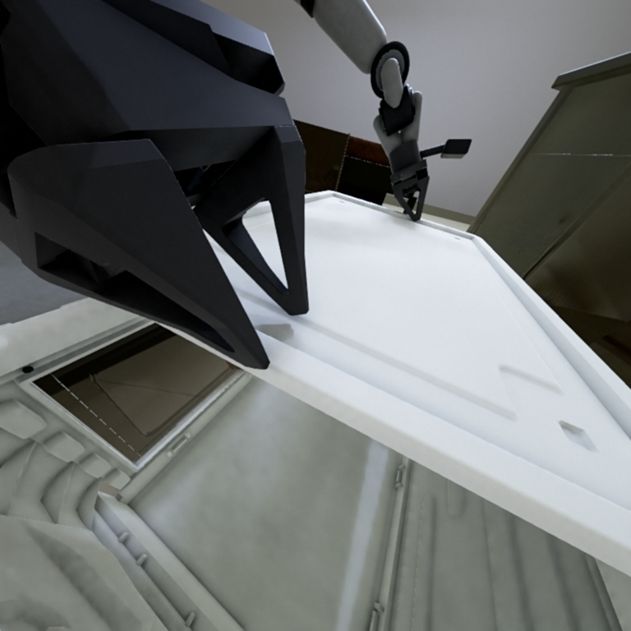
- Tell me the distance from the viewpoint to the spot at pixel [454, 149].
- Approx. 380 millimeters
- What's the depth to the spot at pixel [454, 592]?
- Approx. 182 millimeters
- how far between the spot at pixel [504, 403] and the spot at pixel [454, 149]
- Approx. 477 millimeters
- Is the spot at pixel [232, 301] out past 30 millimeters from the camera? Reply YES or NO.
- YES
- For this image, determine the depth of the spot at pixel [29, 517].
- Approx. 150 millimeters
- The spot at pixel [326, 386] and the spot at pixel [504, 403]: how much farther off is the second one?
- Approx. 22 millimeters
